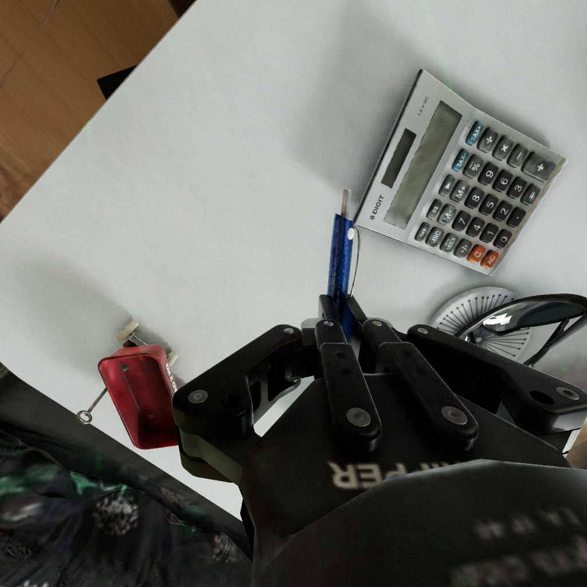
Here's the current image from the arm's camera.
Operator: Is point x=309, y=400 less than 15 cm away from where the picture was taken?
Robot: Yes.
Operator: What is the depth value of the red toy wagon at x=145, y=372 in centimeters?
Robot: 24.6 cm.
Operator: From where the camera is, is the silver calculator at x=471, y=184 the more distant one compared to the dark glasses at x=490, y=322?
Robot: No.
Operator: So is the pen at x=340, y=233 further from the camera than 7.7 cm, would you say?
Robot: Yes.
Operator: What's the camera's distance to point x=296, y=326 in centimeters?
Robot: 26.6 cm.
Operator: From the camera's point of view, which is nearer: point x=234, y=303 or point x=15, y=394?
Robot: Point x=234, y=303.
